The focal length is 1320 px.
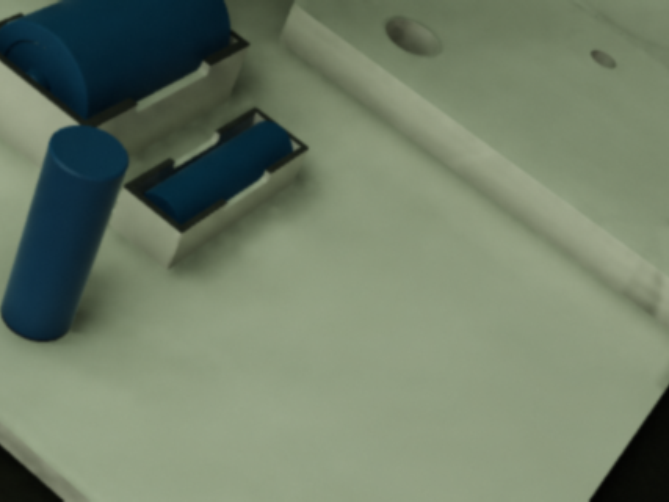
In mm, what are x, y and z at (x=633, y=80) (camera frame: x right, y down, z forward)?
(98, -56, 434)

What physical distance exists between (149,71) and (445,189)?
9.6cm

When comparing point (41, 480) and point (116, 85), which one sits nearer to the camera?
point (41, 480)

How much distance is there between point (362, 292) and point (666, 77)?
16.6 cm

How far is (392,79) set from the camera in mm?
384

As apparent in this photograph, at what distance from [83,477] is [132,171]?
95 millimetres

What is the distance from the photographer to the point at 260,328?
31.2 centimetres

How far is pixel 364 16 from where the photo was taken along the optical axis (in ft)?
1.315

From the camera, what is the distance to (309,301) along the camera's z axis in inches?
12.77

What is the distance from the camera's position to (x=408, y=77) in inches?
15.19

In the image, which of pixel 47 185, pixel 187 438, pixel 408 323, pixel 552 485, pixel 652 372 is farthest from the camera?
pixel 652 372

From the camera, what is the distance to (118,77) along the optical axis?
0.318m

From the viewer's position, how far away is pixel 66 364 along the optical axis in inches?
11.14

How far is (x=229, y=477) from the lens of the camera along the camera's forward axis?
278 millimetres

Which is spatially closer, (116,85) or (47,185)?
(47,185)

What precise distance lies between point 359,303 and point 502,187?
0.235ft

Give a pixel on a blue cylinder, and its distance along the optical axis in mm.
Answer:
(60, 251), 265 mm

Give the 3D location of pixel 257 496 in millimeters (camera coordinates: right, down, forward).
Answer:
(-16, 51, 277)
